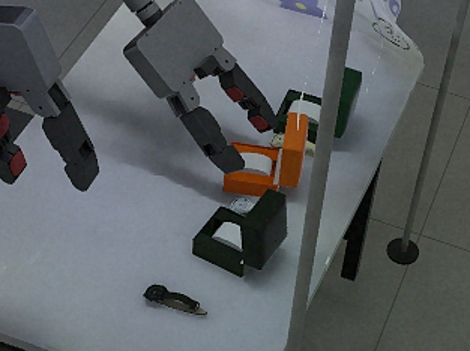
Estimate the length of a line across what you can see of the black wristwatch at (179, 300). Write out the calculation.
Real size ≈ 10.2 cm
Edges: (145, 289), (201, 307)
Size in the image = √((201 - 145)² + (307 - 289)²) = 59 px
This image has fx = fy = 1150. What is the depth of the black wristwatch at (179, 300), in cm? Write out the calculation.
Depth = focal length × real size / size in the image = 1150 × 10.2 / 59 = 198.8 cm
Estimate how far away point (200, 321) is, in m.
1.992
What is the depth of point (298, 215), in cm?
218.5
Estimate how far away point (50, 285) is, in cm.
199.6
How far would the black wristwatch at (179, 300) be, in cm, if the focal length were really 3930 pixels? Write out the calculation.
Depth = focal length × real size / size in the image = 3930 × 10.2 / 59 = 679.4 cm
